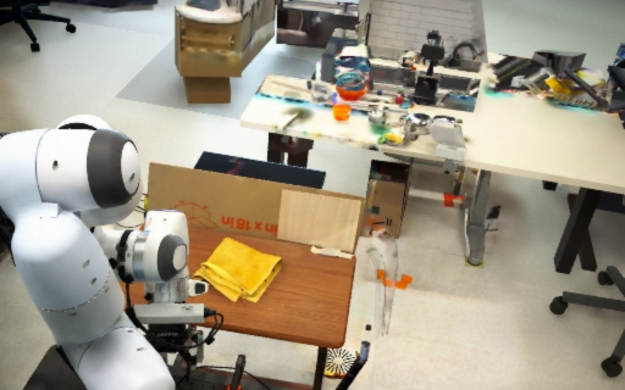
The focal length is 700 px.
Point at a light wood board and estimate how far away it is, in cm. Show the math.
Location: (304, 218)
Edge pixels: (279, 215), (357, 226)
Apparent size = √((357 - 279)² + (226 - 215)²) = 79 px
Physical size ≈ 21.5 cm
Depth = focal length × physical size / apparent size = 700 × 21.5 / 79 = 190.5 cm
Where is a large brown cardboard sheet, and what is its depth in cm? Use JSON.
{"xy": [248, 204], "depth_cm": 190.3}
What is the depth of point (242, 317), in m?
1.663
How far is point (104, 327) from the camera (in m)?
0.958
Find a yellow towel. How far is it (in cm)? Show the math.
Location: (244, 279)
Edge pixels: (211, 255), (268, 285)
Apparent size = √((268 - 211)² + (285 - 255)²) = 64 px
Physical size ≈ 17.1 cm
Depth = focal length × physical size / apparent size = 700 × 17.1 / 64 = 187.0 cm
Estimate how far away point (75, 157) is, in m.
0.865
